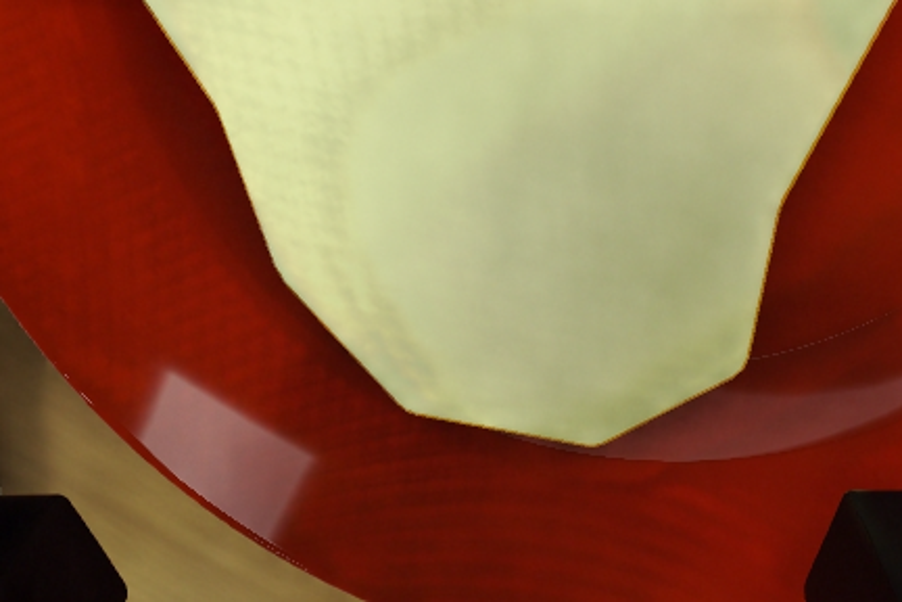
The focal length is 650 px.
[request] Which is closer to the hand's fingertips, the surface at (134, 400) or the surface at (520, 536)?
A. the surface at (520, 536)
B. the surface at (134, 400)
[reply] A.
[request] so is the surface at (702, 483) left of the tool tip or what
A. Yes
B. No
[reply] B.
[request] Camera distance of the surface at (702, 483)?
A. 11 cm
B. 3 cm
C. 5 cm
D. 1 cm
[reply] A.
